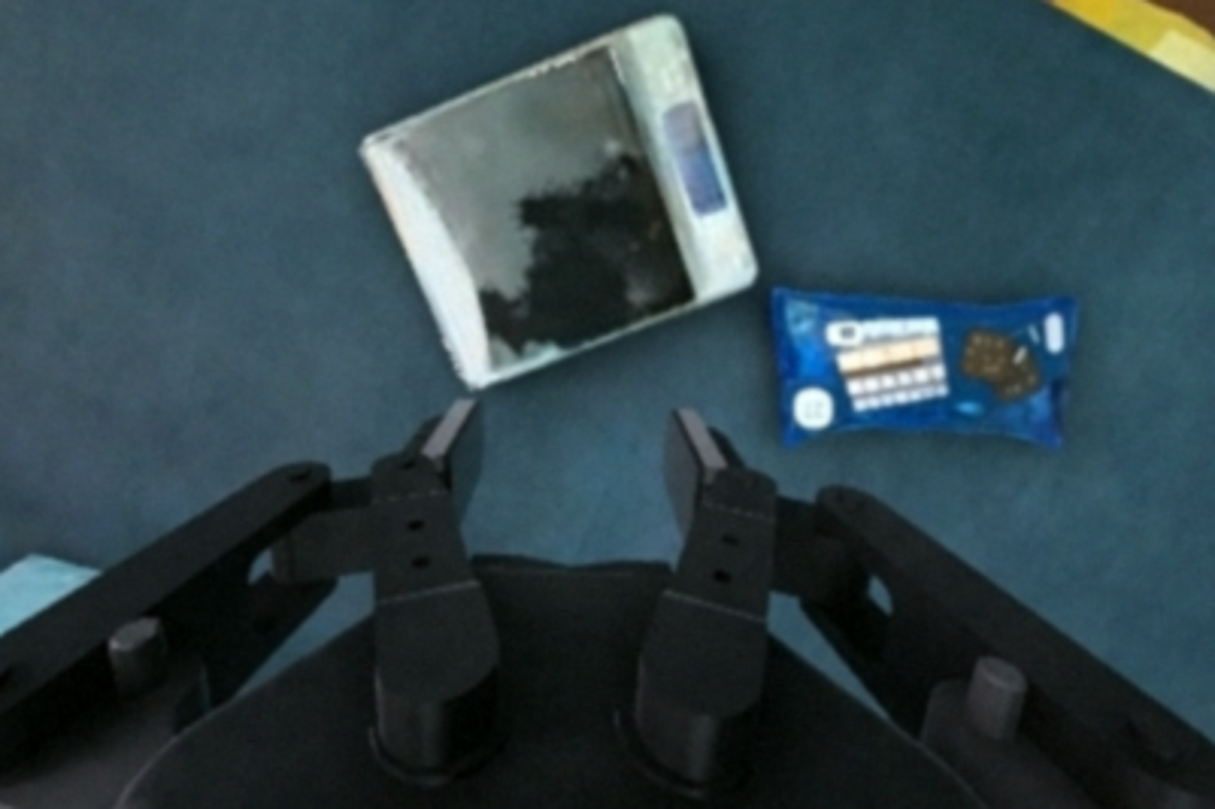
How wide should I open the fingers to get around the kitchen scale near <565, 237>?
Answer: 0.123 metres
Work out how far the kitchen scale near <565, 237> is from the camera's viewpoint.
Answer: 0.204 metres
